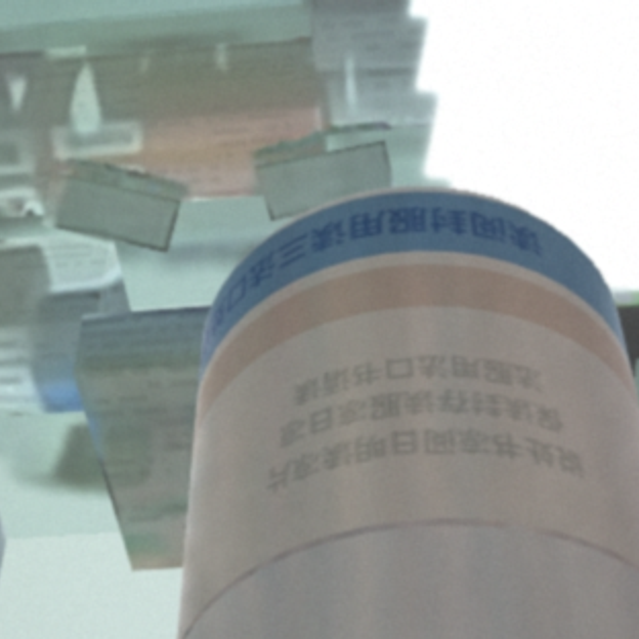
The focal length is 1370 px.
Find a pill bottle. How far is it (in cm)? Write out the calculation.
Position in the image: (508, 361)
Opposite edges: (195, 434), (638, 401)
Size in pixels = √((638 - 195)² + (434 - 401)²) = 444 px
True size ≈ 3.6 cm
Depth = focal length · true size / size in pixels = 1370 · 3.6 / 444 = 11.1 cm
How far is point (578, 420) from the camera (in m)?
0.103
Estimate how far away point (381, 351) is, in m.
0.105
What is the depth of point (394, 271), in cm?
11.2
